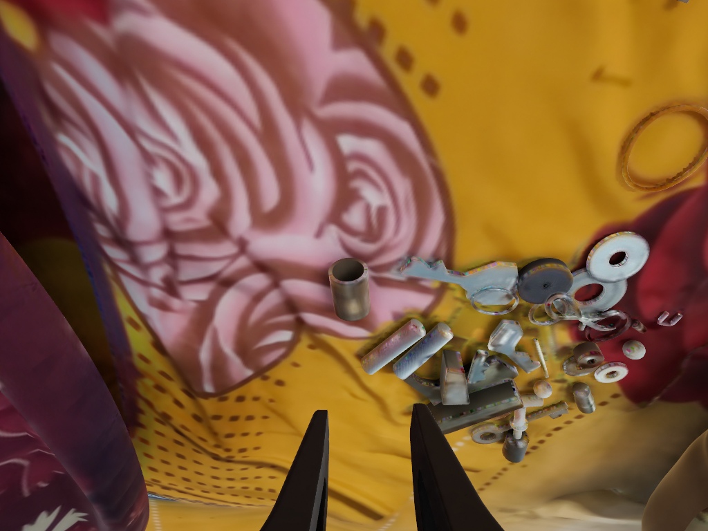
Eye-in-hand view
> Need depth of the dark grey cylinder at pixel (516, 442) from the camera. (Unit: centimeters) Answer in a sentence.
The dark grey cylinder at pixel (516, 442) appears at a camera distance of 23.6 centimeters.
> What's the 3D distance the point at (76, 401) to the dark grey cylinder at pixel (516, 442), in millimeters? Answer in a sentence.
A string stretched from the point at (76, 401) to the dark grey cylinder at pixel (516, 442) would measure 218 millimeters.
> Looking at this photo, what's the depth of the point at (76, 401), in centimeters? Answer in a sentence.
From the lens, the point at (76, 401) is about 10.6 centimeters away.
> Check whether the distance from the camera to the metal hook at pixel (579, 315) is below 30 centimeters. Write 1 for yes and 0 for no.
1
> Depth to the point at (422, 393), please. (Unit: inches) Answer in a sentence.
The distance from the camera to the point at (422, 393) is 8.5 inches.
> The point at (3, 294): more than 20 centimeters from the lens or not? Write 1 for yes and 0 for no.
0
